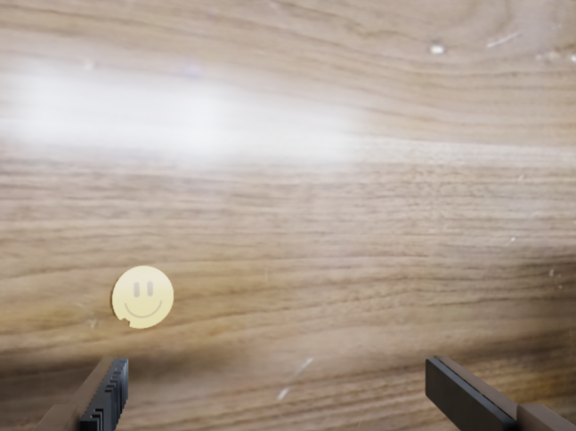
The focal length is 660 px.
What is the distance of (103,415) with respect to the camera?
15.3 cm

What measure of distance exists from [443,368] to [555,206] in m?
0.204

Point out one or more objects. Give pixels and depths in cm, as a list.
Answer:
- yellow smiley sticker (136, 290): 26.0 cm

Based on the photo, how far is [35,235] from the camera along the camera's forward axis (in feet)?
0.791

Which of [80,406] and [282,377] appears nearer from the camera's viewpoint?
[80,406]

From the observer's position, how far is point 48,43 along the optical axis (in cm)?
23.9

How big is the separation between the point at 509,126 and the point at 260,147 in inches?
5.58

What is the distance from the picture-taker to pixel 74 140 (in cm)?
24.6

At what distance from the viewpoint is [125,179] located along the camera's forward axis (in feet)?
0.842

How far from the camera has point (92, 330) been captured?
254 mm

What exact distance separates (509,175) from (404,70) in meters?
0.083

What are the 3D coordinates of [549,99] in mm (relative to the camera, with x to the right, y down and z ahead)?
(136, -61, 363)

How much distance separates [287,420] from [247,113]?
0.138 meters

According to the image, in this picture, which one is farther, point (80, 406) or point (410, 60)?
point (410, 60)

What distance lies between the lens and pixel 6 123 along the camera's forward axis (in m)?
0.234

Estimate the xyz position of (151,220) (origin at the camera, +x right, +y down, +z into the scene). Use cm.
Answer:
(-5.5, 0.2, 26.3)

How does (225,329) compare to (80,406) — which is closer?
(80,406)

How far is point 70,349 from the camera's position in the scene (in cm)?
25.0
